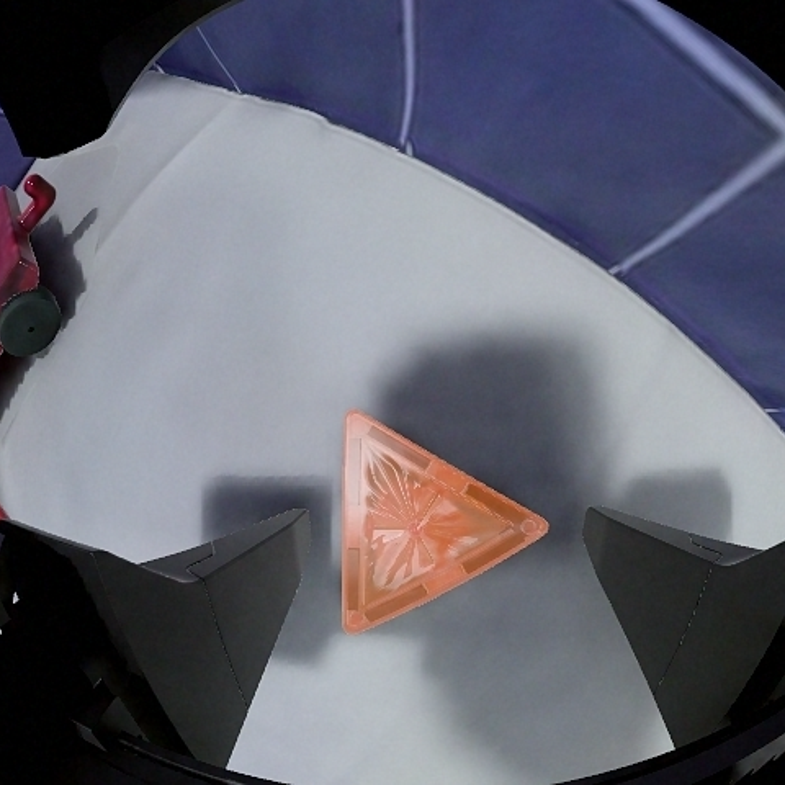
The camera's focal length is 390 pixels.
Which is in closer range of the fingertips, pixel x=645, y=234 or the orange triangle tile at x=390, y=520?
The orange triangle tile at x=390, y=520.
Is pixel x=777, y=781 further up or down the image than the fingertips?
Down.
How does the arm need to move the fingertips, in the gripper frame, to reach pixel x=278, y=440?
Left by 5.4 cm, up by 2.0 cm, forward by 1.9 cm.
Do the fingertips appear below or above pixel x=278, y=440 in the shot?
Below.
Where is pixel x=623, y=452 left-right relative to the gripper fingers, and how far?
Right by 6.1 cm.
